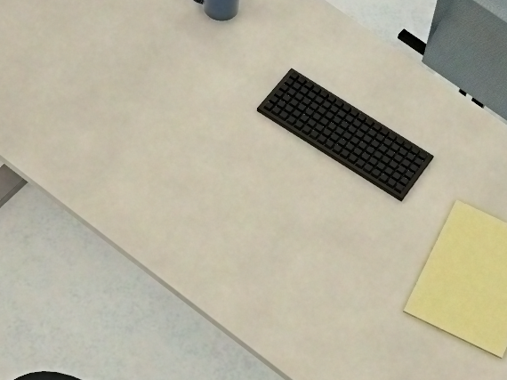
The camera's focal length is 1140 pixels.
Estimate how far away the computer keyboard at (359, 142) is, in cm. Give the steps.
Real size ≈ 35.6 cm
Edge pixels: (273, 89), (417, 179)
Size in pixels = √((417 - 273)² + (179 - 89)²) = 170 px
Depth = focal length × real size / size in pixels = 1140 × 35.6 / 170 = 238.7 cm
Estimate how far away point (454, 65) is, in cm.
277.9
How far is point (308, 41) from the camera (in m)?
2.47
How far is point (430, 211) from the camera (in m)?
2.32
